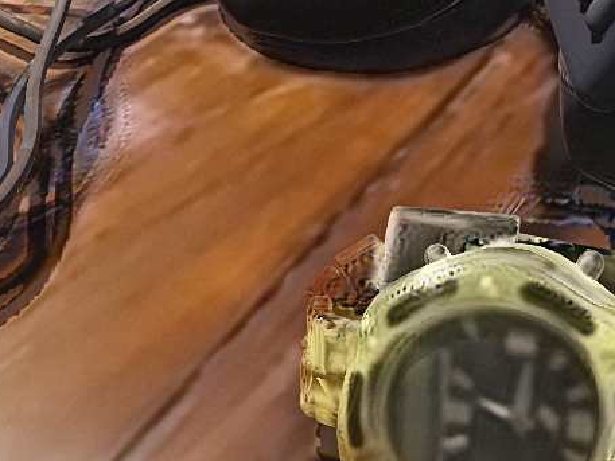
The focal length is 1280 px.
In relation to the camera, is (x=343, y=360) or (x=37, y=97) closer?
(x=343, y=360)

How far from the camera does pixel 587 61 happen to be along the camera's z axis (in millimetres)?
211

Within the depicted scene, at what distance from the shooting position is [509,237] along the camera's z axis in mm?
186

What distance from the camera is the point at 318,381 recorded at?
0.608ft

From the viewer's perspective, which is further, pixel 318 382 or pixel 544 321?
pixel 318 382

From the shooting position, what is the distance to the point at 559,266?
0.165 m

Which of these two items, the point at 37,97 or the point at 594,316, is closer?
the point at 594,316

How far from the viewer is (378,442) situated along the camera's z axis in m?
0.172

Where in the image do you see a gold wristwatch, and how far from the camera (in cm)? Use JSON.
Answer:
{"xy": [467, 405], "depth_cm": 16.9}

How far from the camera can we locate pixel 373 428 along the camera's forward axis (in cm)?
17.2

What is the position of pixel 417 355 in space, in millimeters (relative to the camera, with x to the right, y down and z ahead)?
(15, 17, 170)

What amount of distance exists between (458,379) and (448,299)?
0.038ft

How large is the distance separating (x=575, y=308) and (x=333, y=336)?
3.7 cm

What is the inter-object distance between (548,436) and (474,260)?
25 millimetres

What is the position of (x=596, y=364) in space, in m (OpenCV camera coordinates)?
(0.037, 0.017, 0.161)

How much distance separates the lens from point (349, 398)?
0.173 m

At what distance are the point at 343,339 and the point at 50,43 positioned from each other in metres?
0.098

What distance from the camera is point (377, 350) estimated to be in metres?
0.170
